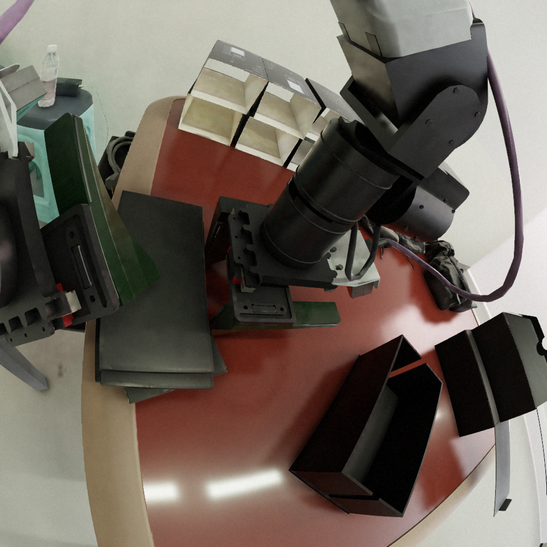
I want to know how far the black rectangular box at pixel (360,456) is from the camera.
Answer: In this image, the depth of the black rectangular box at pixel (360,456) is roughly 0.258 meters.
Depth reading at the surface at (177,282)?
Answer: The range from the camera to the surface at (177,282) is 0.225 meters.
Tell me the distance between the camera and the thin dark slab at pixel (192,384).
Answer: The camera sees the thin dark slab at pixel (192,384) at a depth of 0.197 meters.
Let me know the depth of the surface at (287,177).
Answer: The distance from the camera to the surface at (287,177) comes out to 0.502 meters.
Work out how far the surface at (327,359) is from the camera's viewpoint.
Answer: The distance between the lens and the surface at (327,359) is 0.318 meters.
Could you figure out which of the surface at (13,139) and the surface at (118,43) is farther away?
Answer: Of the surface at (13,139) and the surface at (118,43), the one sitting further away is the surface at (118,43).
